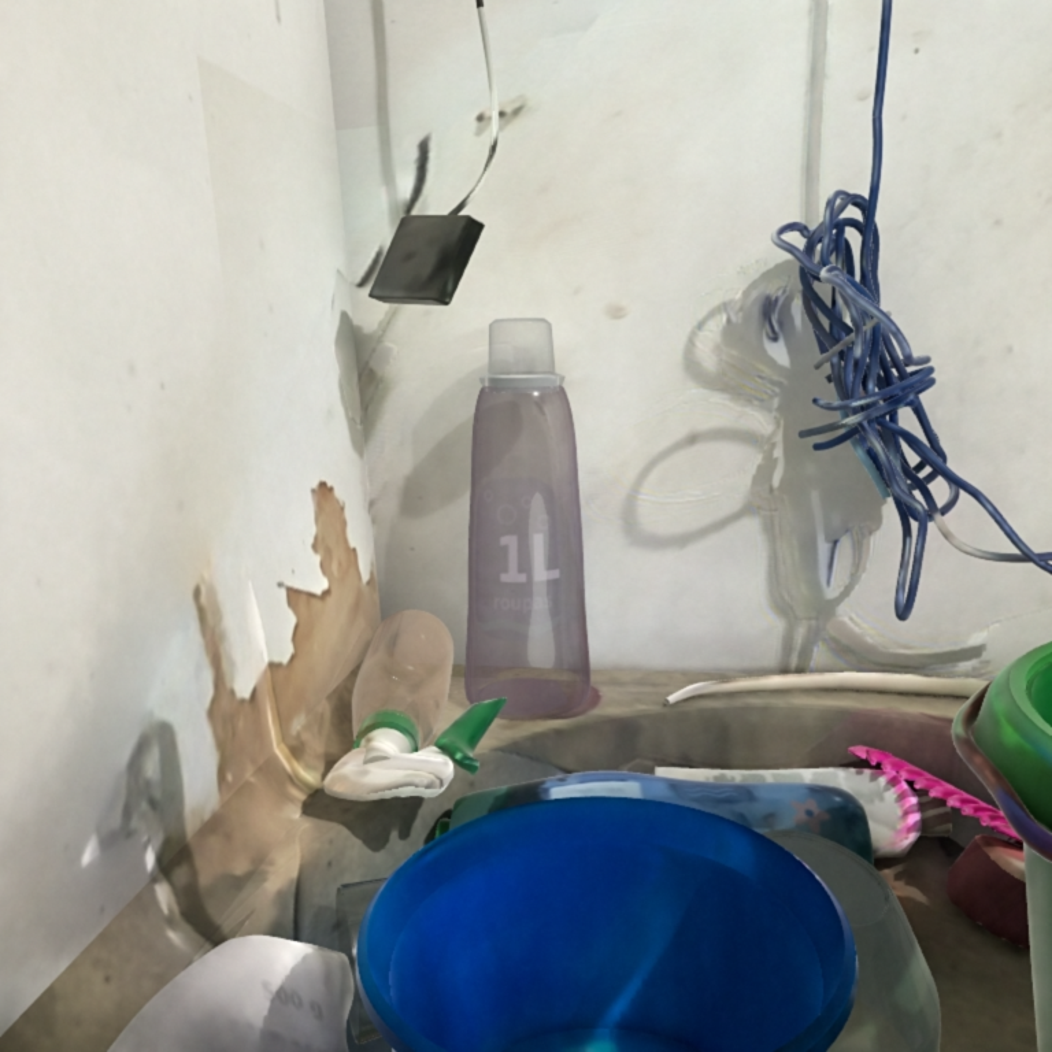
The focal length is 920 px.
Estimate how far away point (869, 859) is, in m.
0.47
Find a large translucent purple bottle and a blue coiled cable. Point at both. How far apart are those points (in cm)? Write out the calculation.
Large translucent purple bottle: pixel (533, 580), depth ≈ 60.2 cm
Blue coiled cable: pixel (856, 369), depth ≈ 56.8 cm
Difference across the image ≈ 24.0 cm
Depth difference = 60.2 − 56.8 = 3.4 cm
Straight-line distance = √(difference across the image² + depth difference²) = √(24.0² + 3.4²) = 24.2 cm
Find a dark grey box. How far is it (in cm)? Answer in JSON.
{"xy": [439, 258], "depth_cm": 57.6}
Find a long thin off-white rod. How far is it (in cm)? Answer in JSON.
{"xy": [904, 681], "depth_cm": 61.8}
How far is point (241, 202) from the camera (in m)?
0.51
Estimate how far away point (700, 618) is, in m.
0.67
